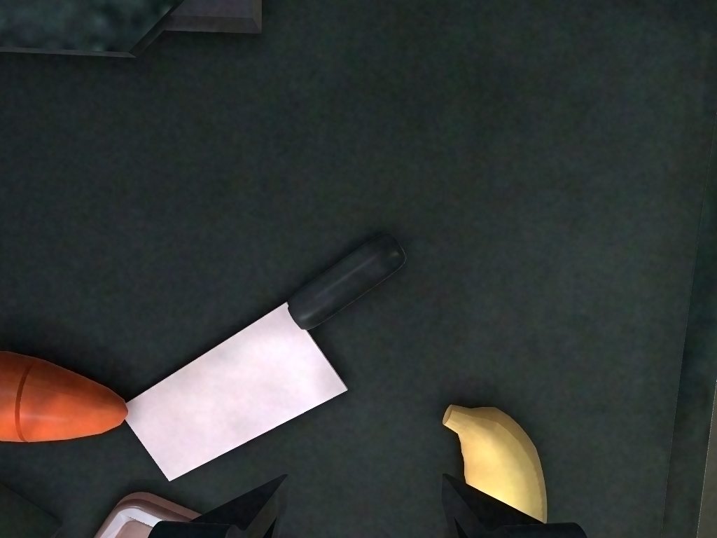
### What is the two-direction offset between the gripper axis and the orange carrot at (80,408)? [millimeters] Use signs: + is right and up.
[-130, 11]

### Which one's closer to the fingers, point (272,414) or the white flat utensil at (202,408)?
point (272,414)

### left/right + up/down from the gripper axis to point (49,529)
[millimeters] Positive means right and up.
[-159, -60]

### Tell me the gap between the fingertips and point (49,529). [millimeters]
184

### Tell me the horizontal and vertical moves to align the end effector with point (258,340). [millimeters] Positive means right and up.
[-51, 38]

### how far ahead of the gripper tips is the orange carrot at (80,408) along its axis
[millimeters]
56

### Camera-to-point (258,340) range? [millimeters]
273

